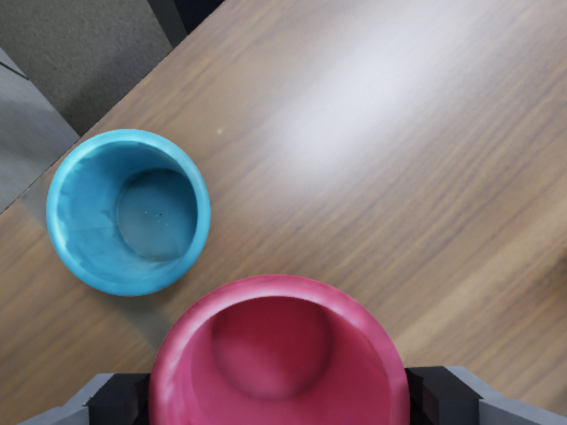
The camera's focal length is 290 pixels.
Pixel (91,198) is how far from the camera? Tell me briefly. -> 143 millimetres or so.
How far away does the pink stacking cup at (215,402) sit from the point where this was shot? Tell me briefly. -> 101 millimetres or so.
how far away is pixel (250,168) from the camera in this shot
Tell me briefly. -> 174 millimetres from the camera.
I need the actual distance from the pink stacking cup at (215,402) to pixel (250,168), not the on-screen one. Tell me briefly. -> Roughly 120 millimetres in a straight line.
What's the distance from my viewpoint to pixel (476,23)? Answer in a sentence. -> It's 185 millimetres away.
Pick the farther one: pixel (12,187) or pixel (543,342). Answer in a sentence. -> The farther one is pixel (12,187).
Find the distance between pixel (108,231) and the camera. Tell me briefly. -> About 154 millimetres from the camera.
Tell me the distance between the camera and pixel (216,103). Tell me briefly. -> Depth: 173 millimetres.
